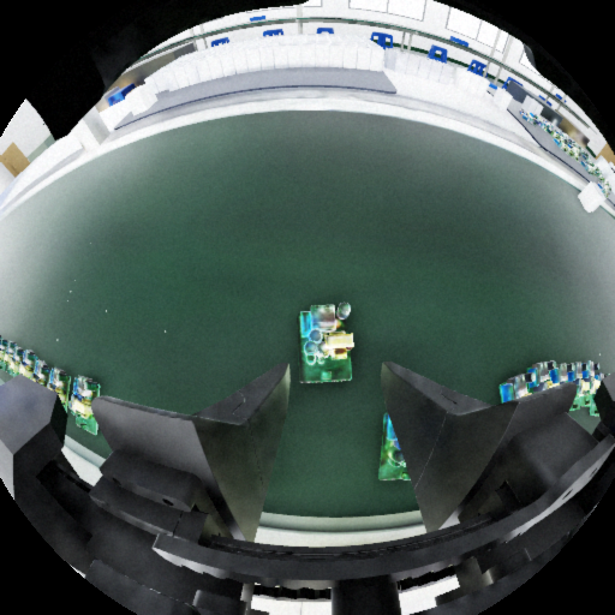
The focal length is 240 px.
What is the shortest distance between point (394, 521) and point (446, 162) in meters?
0.323

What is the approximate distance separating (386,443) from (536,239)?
10.12 inches

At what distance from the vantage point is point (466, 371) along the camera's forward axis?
0.434 ft

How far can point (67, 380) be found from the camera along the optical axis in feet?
0.425

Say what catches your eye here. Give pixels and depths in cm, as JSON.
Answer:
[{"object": "flat sheet", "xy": [173, 99], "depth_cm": 27.0}, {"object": "green circuit board", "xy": [87, 393], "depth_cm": 12.3}]

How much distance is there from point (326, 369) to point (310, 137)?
0.235m

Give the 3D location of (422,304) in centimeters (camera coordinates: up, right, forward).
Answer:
(0.2, 7.7, 14.9)

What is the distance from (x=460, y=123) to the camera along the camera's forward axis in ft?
0.720

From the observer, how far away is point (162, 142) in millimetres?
242

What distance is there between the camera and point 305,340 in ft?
0.461

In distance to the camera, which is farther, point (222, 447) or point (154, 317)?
point (154, 317)

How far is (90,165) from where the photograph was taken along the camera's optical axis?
0.257 metres

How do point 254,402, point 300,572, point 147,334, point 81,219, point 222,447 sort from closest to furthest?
point 300,572
point 222,447
point 254,402
point 147,334
point 81,219

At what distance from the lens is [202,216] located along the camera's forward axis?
18.2cm

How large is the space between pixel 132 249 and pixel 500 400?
1.053 ft

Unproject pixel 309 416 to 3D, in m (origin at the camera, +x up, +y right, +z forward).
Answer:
(-0.062, 0.001, 0.129)

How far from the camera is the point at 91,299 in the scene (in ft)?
0.524

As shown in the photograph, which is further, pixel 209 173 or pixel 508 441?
pixel 209 173
